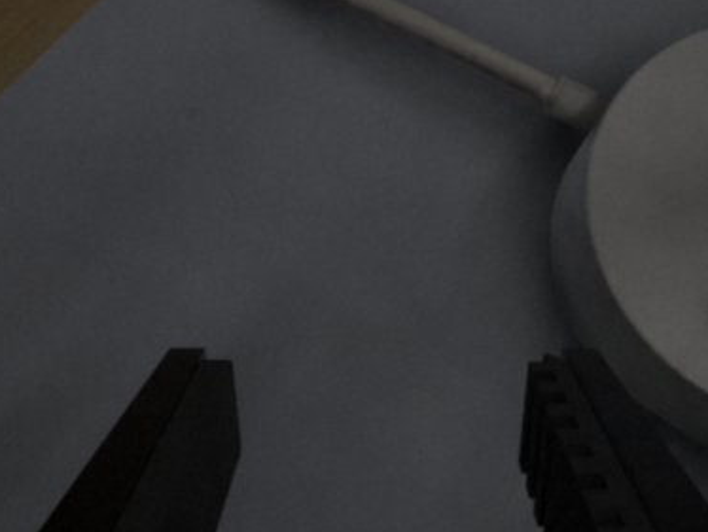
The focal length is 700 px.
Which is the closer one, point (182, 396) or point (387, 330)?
point (182, 396)

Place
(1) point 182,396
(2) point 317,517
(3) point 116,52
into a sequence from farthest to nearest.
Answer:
(3) point 116,52
(2) point 317,517
(1) point 182,396

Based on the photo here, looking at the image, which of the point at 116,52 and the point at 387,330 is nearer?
the point at 387,330

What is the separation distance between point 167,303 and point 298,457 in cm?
5.1

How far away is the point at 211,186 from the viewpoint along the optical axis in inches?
7.42

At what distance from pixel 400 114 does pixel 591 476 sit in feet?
0.51

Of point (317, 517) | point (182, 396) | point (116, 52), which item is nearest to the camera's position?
point (182, 396)

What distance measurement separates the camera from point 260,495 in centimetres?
16.3

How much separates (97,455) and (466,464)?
0.411ft

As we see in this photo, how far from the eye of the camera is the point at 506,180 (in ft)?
0.62

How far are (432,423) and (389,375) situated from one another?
0.052ft

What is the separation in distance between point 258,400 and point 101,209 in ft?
0.22

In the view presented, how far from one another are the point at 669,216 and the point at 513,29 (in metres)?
0.08

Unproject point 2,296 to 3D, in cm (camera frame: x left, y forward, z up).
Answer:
(8.8, 17.9, -0.8)

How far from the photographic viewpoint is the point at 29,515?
16.2cm

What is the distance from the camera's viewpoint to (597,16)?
0.669ft

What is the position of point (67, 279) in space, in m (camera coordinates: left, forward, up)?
(0.073, 0.181, -0.004)

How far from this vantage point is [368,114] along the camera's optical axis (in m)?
0.20

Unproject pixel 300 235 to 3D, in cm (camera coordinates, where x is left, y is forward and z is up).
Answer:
(1.4, 18.4, 0.8)

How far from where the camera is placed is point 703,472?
0.16 meters

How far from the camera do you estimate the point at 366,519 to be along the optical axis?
16.1 cm

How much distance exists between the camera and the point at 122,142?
0.19 meters
